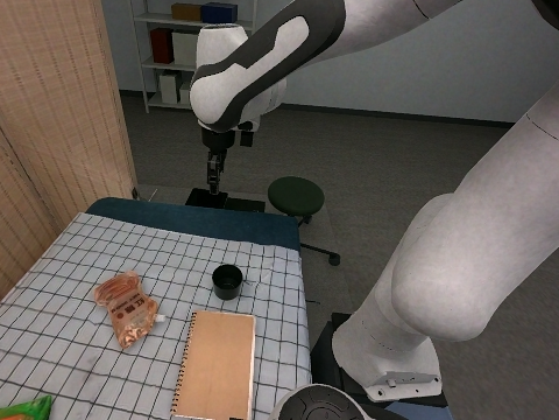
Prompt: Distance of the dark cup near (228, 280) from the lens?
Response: 28.3 inches

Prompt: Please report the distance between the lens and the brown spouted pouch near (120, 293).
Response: 24.5 inches

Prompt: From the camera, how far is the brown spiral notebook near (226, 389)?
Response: 21.0 inches

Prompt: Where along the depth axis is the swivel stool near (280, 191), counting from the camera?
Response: 59.9 inches

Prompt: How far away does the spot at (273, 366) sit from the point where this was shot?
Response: 23.3 inches

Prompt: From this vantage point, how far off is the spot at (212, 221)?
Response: 35.1 inches

